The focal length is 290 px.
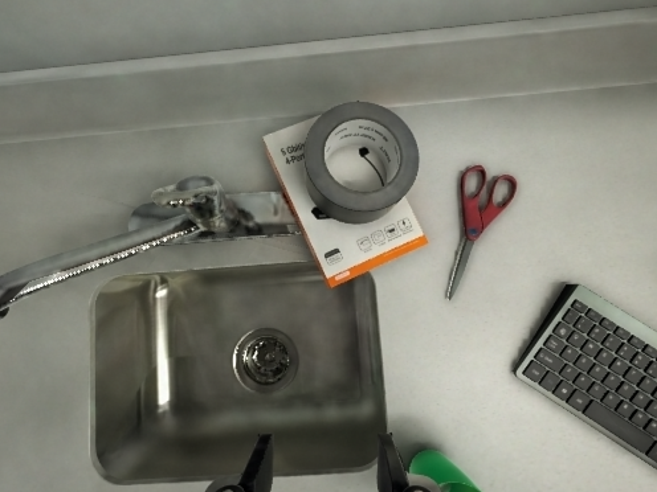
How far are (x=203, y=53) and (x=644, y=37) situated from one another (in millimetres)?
466

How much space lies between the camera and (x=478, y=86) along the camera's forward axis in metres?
0.381

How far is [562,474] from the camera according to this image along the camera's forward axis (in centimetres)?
33.4

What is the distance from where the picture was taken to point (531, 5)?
0.291 m

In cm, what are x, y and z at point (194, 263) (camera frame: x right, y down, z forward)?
(-17.9, 2.6, 38.8)

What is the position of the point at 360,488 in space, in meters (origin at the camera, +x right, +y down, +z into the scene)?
(0.039, 0.300, 0.341)

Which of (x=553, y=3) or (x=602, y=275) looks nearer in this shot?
(x=553, y=3)

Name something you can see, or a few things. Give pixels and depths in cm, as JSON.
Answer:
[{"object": "red-handled scissors", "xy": [469, 216], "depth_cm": 37.3}, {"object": "sink strainer", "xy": [262, 359], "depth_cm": 54.4}, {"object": "tape roll", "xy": [403, 152], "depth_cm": 30.1}]

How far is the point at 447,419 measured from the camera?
0.348 m

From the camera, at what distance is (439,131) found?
0.399 m

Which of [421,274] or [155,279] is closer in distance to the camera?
[421,274]

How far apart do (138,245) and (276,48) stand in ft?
0.811

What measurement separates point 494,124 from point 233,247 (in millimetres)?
384

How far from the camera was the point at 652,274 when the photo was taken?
36.2cm

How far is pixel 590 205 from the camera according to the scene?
377 millimetres

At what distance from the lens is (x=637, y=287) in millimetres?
360

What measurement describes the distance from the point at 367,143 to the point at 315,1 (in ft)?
0.442

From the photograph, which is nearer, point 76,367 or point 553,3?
point 553,3
